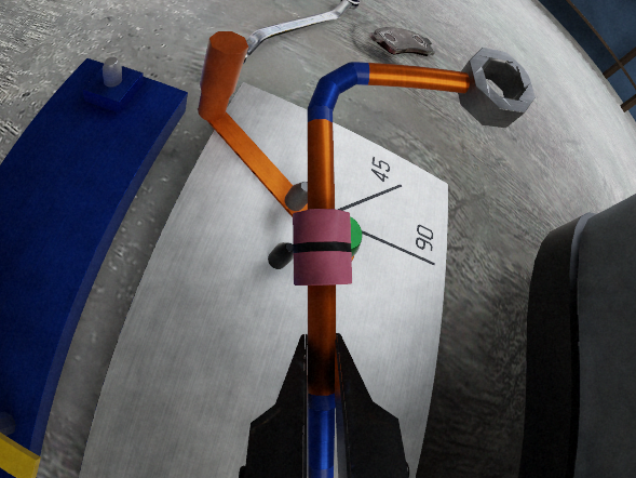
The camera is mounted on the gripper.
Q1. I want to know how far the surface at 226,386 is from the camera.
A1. 164 millimeters

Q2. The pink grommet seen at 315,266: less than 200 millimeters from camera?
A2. yes

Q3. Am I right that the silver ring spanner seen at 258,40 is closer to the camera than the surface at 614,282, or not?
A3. no

